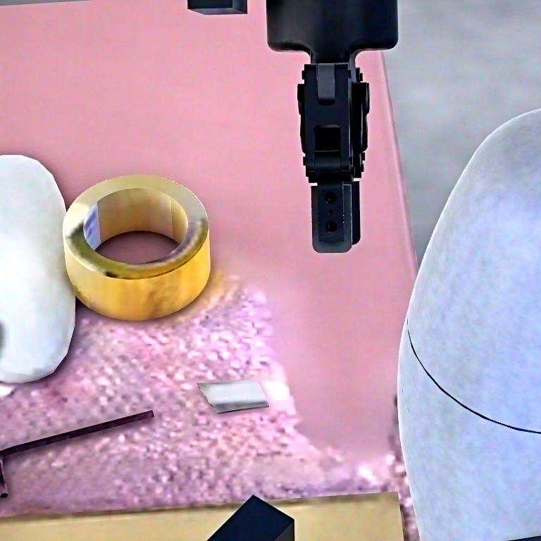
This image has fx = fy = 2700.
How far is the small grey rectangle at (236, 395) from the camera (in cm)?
190.9
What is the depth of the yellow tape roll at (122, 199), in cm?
195.5
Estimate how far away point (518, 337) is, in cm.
108.3
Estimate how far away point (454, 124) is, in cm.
311.2
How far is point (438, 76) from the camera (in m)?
3.167
